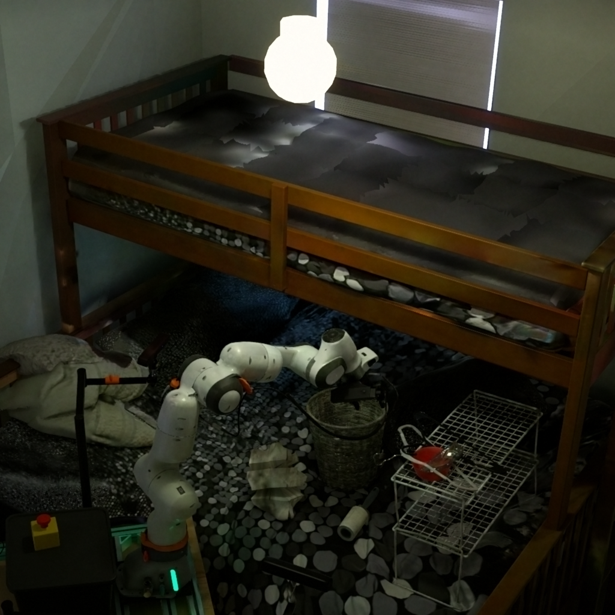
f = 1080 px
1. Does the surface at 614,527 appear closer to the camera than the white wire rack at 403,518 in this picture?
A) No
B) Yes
A
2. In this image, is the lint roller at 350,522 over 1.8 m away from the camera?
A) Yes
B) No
A
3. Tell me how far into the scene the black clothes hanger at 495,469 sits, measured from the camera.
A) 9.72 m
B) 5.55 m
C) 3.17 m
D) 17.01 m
C
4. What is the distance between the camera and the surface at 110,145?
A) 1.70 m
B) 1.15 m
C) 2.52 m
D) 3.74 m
D
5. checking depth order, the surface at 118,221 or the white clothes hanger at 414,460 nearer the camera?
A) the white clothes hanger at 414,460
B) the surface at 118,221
A
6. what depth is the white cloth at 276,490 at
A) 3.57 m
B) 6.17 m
A
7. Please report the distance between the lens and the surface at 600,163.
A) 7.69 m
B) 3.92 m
B
